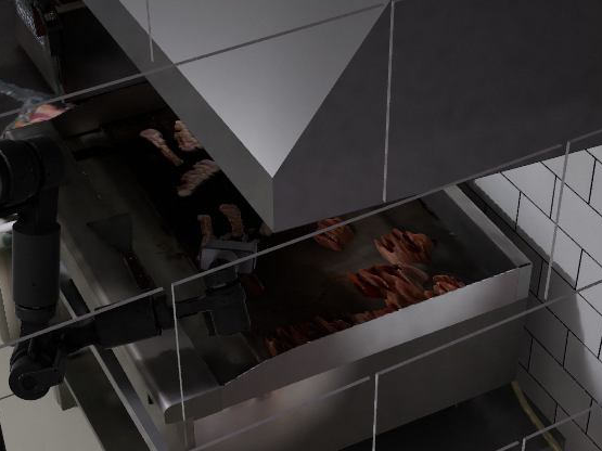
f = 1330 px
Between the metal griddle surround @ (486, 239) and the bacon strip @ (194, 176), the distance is 0.63 metres.
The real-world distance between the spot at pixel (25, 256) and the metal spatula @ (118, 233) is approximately 0.50 metres.
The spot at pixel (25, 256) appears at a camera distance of 2.04 metres.
